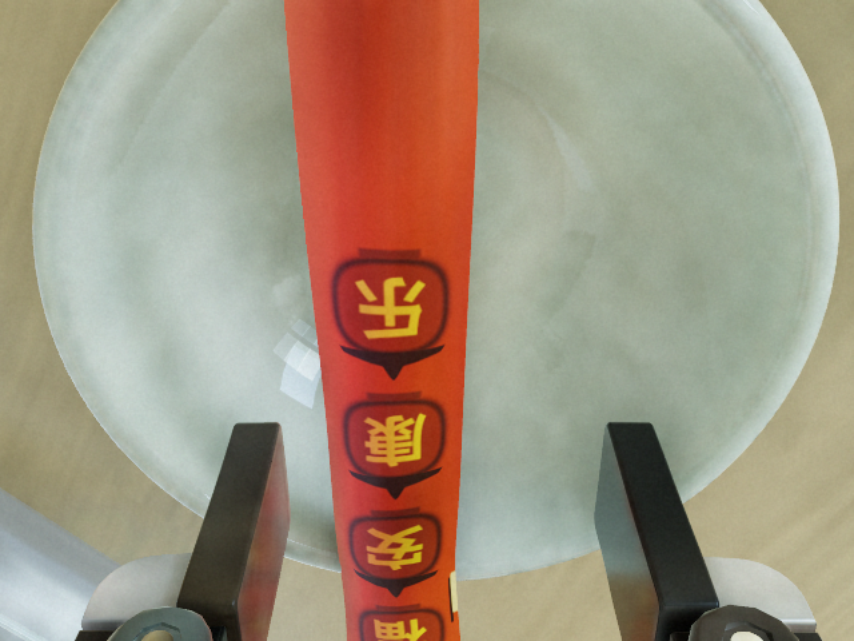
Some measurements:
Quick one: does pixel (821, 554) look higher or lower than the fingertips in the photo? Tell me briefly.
Pixel (821, 554) is lower in the photo.
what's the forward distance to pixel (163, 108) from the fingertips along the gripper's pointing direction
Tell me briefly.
Around 0.035 metres forward.
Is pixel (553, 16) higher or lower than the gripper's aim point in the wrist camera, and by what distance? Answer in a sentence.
Move 0.060 metres up.
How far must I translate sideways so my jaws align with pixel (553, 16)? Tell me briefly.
Should be 0.020 metres to the right.
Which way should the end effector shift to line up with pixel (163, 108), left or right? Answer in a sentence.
For pixel (163, 108), it's left.
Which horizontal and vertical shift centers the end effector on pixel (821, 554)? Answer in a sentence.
The move is 0.117 metres to the right and 0.102 metres down.
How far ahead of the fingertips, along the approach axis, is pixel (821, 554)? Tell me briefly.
Looks like 0.080 metres.
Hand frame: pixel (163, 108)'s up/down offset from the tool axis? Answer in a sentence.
Shift 0.048 metres up to line up.
